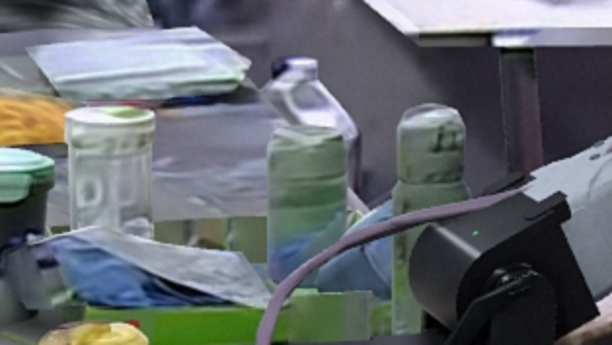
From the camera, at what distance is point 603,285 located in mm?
1230

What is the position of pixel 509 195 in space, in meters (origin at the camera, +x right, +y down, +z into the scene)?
(0.096, 0.011, 1.251)

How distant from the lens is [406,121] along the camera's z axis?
2011mm

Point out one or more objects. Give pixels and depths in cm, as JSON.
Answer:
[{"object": "dark cup", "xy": [6, 221], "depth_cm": 223.2}]

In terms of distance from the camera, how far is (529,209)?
1223mm

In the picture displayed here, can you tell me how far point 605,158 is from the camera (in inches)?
48.93

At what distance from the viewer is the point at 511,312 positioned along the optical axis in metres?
1.200

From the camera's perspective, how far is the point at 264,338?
1.209 m

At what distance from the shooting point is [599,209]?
4.013 feet

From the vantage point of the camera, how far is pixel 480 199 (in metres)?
1.254
